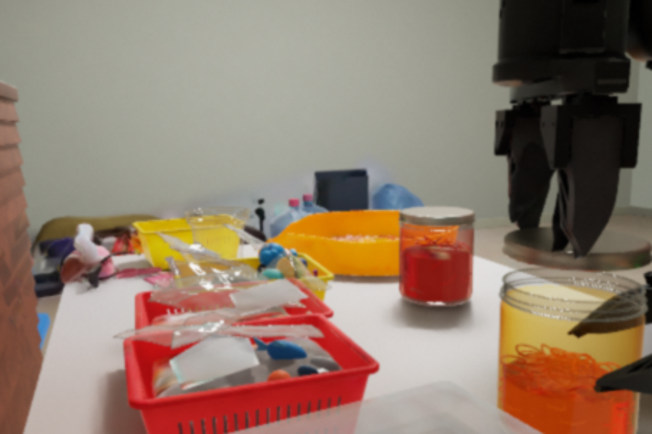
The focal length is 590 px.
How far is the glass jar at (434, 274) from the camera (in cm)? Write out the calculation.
Physical size ~ 8.8 cm
Edges: (434, 305), (436, 227)
Apparent size = sqrt((436 - 434)**2 + (305 - 227)**2) = 78 px
Depth = focal length * physical size / apparent size = 590 * 8.8 / 78 = 66.6 cm
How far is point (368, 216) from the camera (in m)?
1.027
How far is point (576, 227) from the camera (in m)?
0.307
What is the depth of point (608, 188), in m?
0.297
